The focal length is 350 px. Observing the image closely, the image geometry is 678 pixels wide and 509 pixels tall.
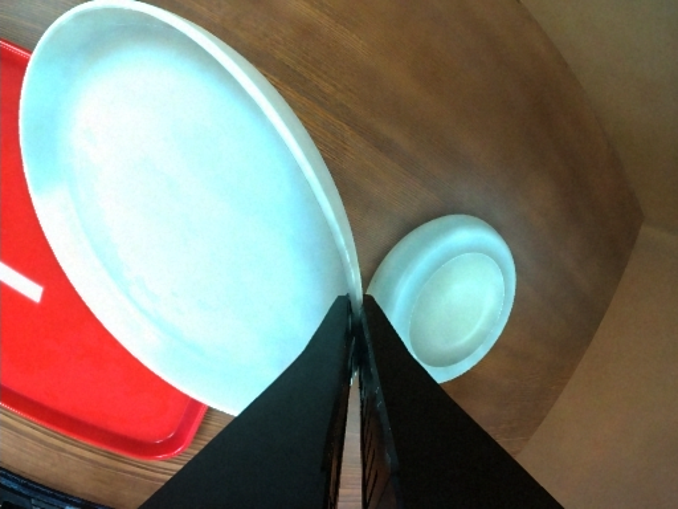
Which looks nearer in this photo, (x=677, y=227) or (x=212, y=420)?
(x=212, y=420)

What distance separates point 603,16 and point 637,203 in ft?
1.355

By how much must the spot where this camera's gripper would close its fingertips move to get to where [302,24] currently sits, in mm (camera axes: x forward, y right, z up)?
(118, -32, 184)

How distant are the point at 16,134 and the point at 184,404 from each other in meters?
0.267

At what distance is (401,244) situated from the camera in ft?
0.969

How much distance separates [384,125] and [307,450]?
0.263 meters

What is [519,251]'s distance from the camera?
369 millimetres

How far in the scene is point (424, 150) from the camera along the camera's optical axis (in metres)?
0.284

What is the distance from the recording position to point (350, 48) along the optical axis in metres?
0.234

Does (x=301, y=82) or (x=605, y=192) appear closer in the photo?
(x=301, y=82)

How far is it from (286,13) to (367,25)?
0.065 metres

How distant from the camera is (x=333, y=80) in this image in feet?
0.784

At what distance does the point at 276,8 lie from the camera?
0.676ft

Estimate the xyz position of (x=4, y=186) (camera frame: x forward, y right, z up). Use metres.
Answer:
(0.169, -0.247, 0.050)

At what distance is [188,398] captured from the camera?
277 mm

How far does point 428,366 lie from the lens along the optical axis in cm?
32.1

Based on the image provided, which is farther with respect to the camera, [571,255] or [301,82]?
[571,255]

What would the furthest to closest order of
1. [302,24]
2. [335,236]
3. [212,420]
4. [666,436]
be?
[666,436], [212,420], [302,24], [335,236]

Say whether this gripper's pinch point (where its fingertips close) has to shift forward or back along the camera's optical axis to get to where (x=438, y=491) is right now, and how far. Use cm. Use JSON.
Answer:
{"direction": "back", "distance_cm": 6.8}

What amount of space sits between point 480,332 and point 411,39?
0.290 metres

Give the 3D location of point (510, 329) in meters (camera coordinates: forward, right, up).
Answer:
(0.410, 0.224, -0.098)

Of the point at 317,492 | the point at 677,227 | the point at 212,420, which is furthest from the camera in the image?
the point at 677,227

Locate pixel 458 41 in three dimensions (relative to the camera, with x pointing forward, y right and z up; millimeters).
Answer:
(261, 108, 192)

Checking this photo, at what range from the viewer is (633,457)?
38.2 cm

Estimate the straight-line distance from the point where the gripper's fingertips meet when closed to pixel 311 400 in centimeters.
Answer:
5.2

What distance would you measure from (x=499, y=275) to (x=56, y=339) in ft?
1.370

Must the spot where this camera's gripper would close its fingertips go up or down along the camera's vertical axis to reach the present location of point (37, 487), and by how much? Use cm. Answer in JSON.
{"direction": "down", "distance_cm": 26.4}
